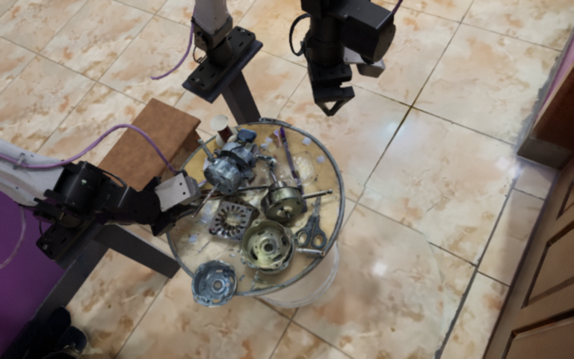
the black scissors at (315, 215) vs the point at (557, 112), which is further away The point at (557, 112) is further.
the square stator plate at (219, 229) vs the point at (15, 217), which is further away The point at (15, 217) is further.
the grey motor at (230, 167) vs the point at (14, 221), which is further away The point at (14, 221) is further.
Report the point-to-point distance between the square stator plate at (219, 229) and the black scissors at (315, 215). Just about 19.6 centimetres.
Quick check: how far is the metal motor component at (285, 192) from the point at (15, 217)? 76.4 centimetres
Estimate how far from the lens the grey metal housing at (204, 290) is. I'd say 81.0 centimetres.
